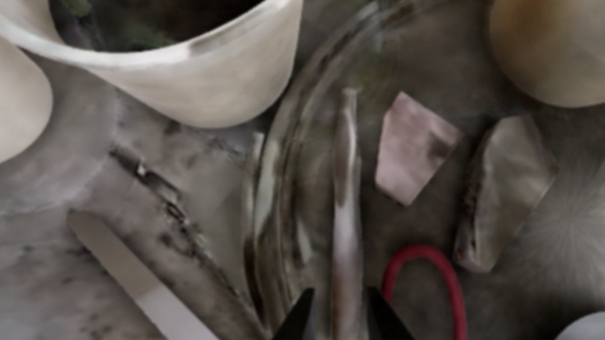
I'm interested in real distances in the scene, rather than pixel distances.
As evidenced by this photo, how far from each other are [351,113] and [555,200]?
10.1 cm

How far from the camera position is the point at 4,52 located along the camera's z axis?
0.145m

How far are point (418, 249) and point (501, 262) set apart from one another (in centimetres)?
3.8

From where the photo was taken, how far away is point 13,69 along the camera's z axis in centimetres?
14.8

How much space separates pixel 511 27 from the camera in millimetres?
126

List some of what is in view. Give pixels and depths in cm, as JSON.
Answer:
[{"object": "long narrow strip", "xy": [346, 152], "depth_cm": 13.7}, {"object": "angular chip", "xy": [508, 149], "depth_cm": 12.7}, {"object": "blue handled knife", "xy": [199, 337], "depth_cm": 14.1}]

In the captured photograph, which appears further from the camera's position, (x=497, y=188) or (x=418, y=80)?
(x=418, y=80)

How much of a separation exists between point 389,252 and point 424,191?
3.2cm

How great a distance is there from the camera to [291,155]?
5.46 inches

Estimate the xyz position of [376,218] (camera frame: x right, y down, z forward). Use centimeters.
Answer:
(3.4, 2.1, 13.7)

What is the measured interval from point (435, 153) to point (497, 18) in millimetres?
69

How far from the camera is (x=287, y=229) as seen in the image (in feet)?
0.440

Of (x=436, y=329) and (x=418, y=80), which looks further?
(x=418, y=80)

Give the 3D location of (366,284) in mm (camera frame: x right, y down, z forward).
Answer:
(28, 48, 131)

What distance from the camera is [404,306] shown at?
0.128m

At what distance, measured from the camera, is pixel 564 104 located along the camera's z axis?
13.8 cm

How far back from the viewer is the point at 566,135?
5.53 inches
